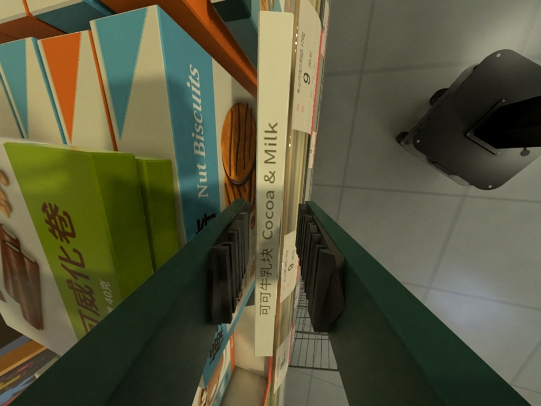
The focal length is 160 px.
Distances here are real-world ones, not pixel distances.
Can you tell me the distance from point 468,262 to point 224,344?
1949 millimetres

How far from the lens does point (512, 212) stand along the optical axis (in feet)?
3.57

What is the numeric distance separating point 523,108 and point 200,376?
1.20 meters

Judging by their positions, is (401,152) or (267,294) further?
(401,152)

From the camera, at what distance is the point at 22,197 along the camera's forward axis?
0.05 meters

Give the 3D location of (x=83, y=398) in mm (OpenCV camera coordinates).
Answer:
(-16, 17, 14)

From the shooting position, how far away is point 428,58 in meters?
1.00

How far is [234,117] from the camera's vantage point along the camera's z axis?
88mm

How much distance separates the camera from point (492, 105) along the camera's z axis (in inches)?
28.64

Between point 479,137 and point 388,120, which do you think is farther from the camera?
point 388,120

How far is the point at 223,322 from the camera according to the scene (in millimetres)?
43

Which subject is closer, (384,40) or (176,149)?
(176,149)

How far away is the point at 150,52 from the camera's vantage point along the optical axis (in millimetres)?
47

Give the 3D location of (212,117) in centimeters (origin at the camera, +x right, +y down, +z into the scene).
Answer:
(-2.5, -3.7, 7.0)

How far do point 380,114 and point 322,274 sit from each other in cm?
148.9

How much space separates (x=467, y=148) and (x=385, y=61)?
747 millimetres

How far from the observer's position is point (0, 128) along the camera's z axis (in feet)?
0.25
